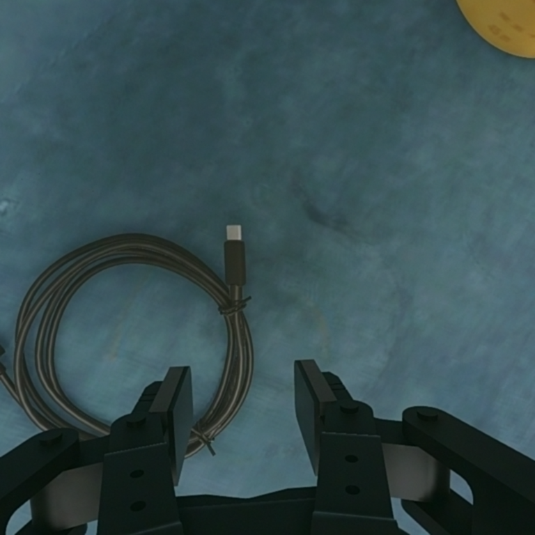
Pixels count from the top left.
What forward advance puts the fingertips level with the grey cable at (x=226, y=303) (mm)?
59 mm

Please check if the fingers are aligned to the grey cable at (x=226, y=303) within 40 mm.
yes

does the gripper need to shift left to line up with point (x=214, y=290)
yes

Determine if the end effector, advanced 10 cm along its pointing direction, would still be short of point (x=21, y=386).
no

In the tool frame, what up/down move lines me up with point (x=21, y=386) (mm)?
16 mm down

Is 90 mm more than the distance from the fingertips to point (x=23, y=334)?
no

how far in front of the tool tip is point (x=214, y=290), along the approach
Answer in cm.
6.0 cm

